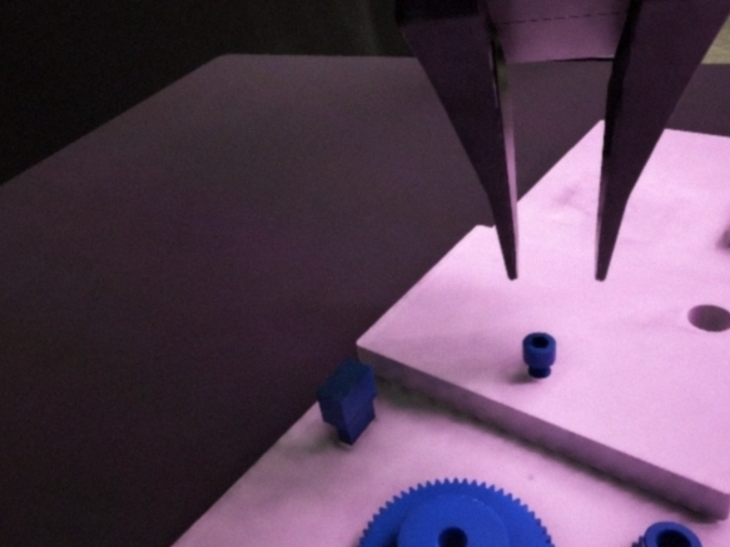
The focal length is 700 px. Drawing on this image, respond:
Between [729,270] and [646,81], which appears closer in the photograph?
[646,81]

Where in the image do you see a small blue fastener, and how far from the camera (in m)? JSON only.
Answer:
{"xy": [537, 361], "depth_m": 0.260}

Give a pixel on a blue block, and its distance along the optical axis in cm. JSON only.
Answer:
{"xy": [336, 393], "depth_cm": 25.7}

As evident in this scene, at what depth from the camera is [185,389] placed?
1.050 ft

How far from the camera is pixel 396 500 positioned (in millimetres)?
235

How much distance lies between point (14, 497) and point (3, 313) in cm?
14.7

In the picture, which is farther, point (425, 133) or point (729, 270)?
point (425, 133)

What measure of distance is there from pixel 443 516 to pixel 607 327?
0.378 ft

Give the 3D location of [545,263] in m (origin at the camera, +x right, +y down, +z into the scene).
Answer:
(0.084, -0.005, 0.327)

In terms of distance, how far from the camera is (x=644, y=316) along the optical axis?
288 millimetres

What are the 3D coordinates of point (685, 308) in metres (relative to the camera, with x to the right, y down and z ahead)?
(0.131, 0.014, 0.288)

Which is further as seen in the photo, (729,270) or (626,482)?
(729,270)

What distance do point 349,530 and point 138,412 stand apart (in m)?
0.124

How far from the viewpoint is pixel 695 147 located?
42.4cm

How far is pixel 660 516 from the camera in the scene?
0.748 ft

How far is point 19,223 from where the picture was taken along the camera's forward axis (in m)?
0.487

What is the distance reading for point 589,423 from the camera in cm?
24.6

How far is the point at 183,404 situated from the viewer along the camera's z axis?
31.2 centimetres

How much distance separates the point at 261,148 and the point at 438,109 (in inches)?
5.54
